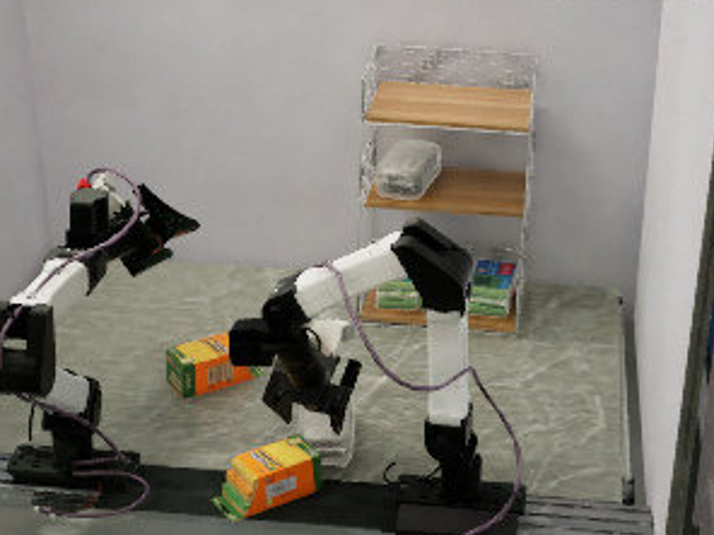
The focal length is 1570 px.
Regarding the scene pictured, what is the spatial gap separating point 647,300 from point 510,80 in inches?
19.04

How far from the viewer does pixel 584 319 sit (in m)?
2.967

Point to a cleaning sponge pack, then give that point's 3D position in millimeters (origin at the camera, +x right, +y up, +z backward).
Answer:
[247,492], at (-166, -342, -2396)

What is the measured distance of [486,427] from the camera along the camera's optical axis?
263.5 cm

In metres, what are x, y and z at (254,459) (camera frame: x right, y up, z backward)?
(-0.158, -0.295, -2.432)

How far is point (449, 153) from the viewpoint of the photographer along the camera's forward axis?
299.6 cm

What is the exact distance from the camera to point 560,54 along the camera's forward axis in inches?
113.28

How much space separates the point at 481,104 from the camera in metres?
2.821

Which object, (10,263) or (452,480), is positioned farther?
(10,263)

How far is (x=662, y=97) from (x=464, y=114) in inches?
13.68

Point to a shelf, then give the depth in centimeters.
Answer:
(449, 102), 283.1 centimeters

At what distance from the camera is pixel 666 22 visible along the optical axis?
8.893 ft

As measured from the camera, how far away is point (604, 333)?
2.918 m

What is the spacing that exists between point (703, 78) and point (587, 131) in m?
0.815

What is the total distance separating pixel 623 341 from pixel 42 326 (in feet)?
3.911

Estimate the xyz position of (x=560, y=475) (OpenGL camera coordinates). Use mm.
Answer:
(326, -333, -2511)

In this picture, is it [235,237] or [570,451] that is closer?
[570,451]

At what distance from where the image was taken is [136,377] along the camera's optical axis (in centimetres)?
277.3

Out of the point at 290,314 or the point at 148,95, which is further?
the point at 148,95

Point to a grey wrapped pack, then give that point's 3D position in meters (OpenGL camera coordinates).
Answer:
[394,174], at (0.067, 0.167, -2.819)
